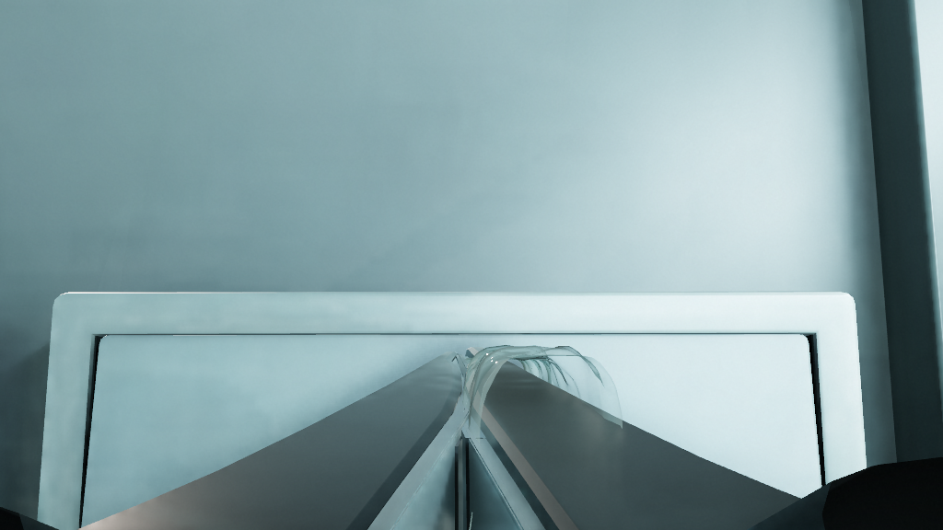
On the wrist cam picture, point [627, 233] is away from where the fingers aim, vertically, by 1.3 cm up.
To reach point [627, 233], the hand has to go right.
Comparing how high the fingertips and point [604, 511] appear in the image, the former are higher.
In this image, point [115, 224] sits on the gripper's left.
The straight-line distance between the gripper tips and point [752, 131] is 5.0 cm.
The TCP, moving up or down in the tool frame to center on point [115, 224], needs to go 1.4 cm up.
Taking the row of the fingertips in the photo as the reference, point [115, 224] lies above it.
